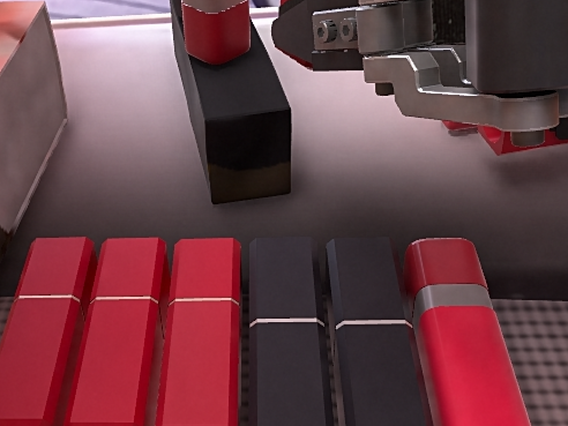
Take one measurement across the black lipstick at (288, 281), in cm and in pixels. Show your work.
Real size ≈ 2.1 cm
Endpoints: (249, 282), (320, 281)
Apparent size = √((320 − 249)² + (282 − 281)²) = 71 px
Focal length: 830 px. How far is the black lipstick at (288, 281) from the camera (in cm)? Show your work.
Distance = focal length × real size / apparent size = 830 × 2.1 / 71 = 24.5 cm
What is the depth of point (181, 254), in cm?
25.3
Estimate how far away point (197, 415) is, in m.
0.205
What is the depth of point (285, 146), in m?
0.291
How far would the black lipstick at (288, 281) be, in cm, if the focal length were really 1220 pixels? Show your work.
Distance = focal length × real size / apparent size = 1220 × 2.1 / 71 = 36.1 cm
